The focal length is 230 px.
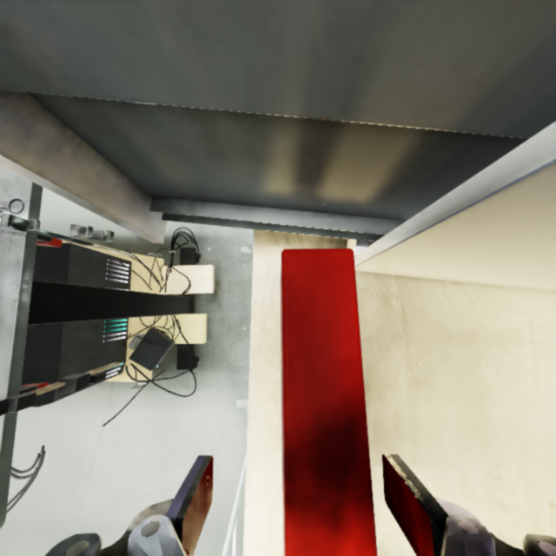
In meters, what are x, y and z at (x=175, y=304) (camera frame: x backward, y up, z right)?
(-0.992, -0.113, -0.434)

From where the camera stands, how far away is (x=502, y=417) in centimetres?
30.6

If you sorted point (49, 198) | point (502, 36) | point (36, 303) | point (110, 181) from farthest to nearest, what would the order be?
point (49, 198), point (36, 303), point (110, 181), point (502, 36)

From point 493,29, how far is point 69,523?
74.62 inches

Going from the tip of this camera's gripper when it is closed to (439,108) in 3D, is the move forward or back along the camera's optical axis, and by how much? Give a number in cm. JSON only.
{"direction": "back", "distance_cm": 2.8}

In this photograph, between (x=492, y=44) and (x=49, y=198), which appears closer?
(x=492, y=44)

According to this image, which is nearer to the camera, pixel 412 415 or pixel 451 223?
pixel 451 223

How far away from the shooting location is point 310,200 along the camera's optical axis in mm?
219

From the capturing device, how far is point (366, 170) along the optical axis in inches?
6.51

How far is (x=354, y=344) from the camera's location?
0.123 m

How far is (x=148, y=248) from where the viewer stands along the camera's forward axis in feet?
4.087

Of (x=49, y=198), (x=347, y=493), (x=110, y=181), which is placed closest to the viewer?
(x=347, y=493)

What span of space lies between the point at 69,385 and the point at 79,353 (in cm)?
56.1

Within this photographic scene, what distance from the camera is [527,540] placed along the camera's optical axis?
0.069m

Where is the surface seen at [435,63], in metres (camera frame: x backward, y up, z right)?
(-0.083, 0.077, 0.056)

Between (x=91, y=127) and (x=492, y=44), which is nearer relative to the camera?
(x=492, y=44)

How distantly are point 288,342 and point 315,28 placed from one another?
0.411 feet

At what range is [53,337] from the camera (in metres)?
0.749

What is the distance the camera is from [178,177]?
20.3cm

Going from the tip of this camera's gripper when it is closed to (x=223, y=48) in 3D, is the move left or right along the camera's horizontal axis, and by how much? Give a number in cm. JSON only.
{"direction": "left", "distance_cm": 3.0}

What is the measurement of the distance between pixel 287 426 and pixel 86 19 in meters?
0.181

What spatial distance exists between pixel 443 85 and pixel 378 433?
14.07 inches

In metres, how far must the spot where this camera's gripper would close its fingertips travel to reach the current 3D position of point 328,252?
0.116

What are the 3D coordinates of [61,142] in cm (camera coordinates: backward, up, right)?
(-15.1, 8.8, -14.1)

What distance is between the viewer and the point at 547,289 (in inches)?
12.48

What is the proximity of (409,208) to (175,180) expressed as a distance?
213 mm

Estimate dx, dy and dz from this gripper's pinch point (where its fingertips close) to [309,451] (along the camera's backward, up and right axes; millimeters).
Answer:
(16, 16, 5)
